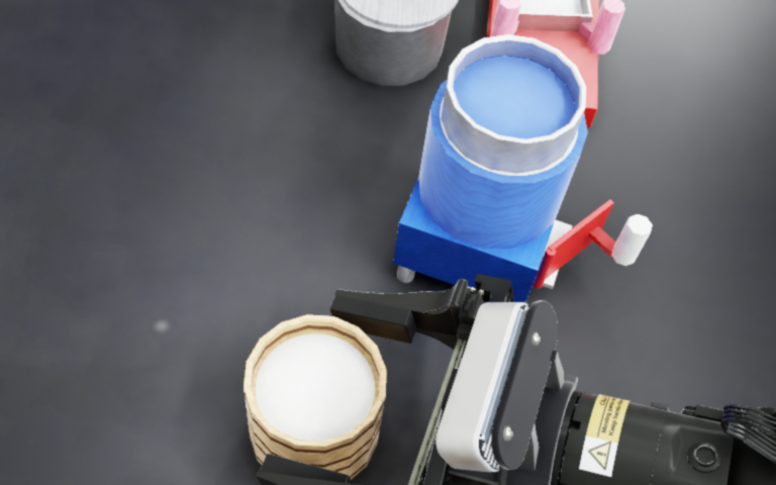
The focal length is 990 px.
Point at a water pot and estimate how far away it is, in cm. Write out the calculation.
Location: (515, 97)
Edge pixels: (444, 92), (582, 115)
Span in the image = √((582 - 444)² + (115 - 92)²) = 140 px
Actual span ≈ 7.1 cm
Distance = focal length · actual span / span in the image = 990 · 7.1 / 140 = 50.2 cm
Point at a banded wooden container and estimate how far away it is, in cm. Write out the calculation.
Location: (322, 377)
Edge pixels: (244, 378), (384, 401)
Span in the image = √((384 - 244)² + (401 - 378)²) = 142 px
Actual span ≈ 7.2 cm
Distance = focal length · actual span / span in the image = 990 · 7.2 / 142 = 50.2 cm
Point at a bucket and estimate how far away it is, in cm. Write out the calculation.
Location: (400, 57)
Edge pixels: (335, 40), (442, 51)
Span in the image = √((442 - 335)² + (51 - 40)²) = 108 px
Actual span ≈ 7.7 cm
Distance = focal length · actual span / span in the image = 990 · 7.7 / 108 = 70.6 cm
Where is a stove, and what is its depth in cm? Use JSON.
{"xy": [457, 236], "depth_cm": 56.2}
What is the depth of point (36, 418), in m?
0.559
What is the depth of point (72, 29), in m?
0.715
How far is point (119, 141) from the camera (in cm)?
66.5
